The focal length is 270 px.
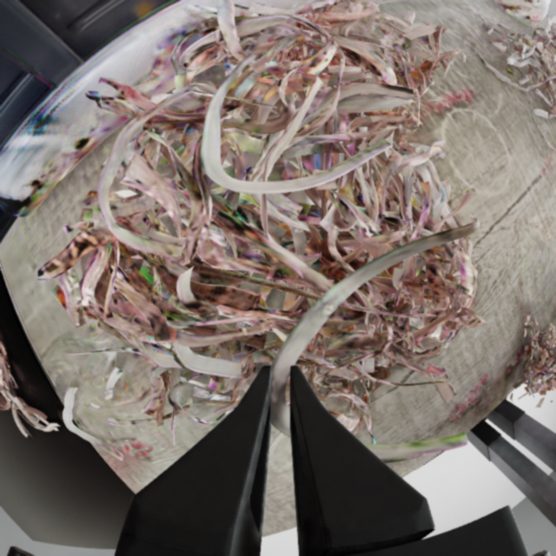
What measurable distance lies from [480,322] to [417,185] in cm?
13.8

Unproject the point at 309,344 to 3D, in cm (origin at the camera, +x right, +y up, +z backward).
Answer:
(2.4, -5.1, -20.5)

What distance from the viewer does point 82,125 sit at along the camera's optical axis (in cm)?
19.1

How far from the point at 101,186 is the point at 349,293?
12.6cm

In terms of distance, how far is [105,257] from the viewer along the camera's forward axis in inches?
5.61

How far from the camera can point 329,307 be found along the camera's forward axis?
10.0cm

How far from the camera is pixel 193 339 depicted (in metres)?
0.146

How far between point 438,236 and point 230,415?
0.085 metres

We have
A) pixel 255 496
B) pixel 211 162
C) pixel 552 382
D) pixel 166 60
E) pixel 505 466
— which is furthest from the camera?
pixel 505 466

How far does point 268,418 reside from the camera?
91 mm

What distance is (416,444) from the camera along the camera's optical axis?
10.2 cm

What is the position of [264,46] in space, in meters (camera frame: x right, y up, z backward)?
(-0.011, 0.193, -0.172)

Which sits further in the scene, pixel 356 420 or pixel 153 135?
pixel 356 420

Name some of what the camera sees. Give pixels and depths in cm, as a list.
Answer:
- bowed strip (298, 343): 10.2 cm
- loose white strip (102, 445): 27.7 cm
- narrow strip (291, 131): 13.6 cm
- strips (27, 412): 27.1 cm

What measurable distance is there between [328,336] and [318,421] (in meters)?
0.119

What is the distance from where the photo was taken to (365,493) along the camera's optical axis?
36 millimetres

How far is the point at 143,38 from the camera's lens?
0.162 meters

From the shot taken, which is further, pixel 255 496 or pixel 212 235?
pixel 212 235
